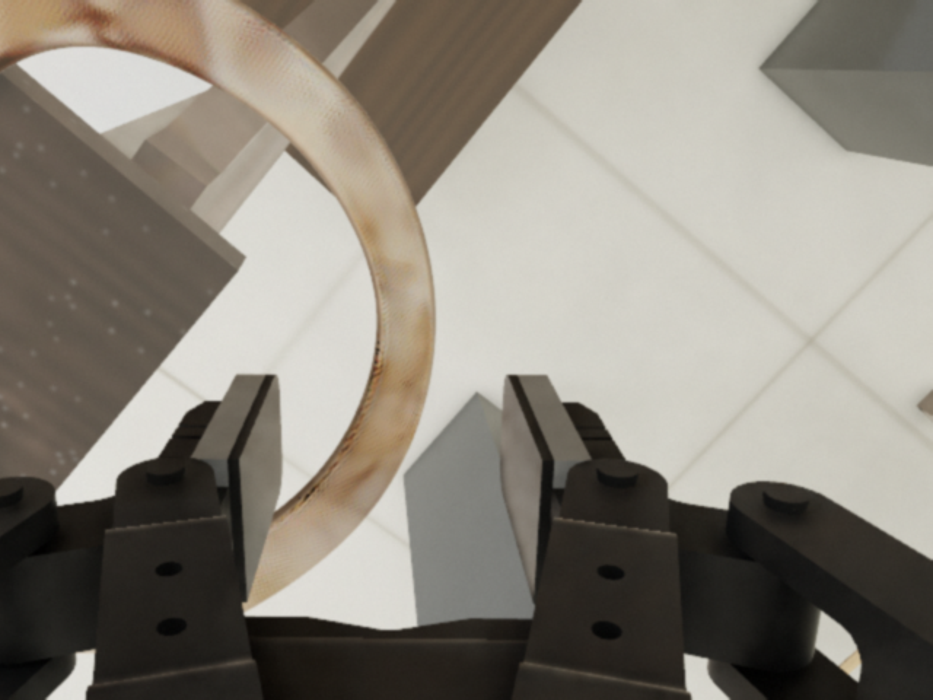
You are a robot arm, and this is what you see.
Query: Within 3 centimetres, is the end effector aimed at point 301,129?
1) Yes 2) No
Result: 2
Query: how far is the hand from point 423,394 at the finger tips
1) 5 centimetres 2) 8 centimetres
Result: 1
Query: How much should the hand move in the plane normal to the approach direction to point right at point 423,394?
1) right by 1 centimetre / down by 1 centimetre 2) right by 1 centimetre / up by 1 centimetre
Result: 1
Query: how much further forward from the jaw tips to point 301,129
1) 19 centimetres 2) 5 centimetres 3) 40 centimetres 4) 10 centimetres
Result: 2
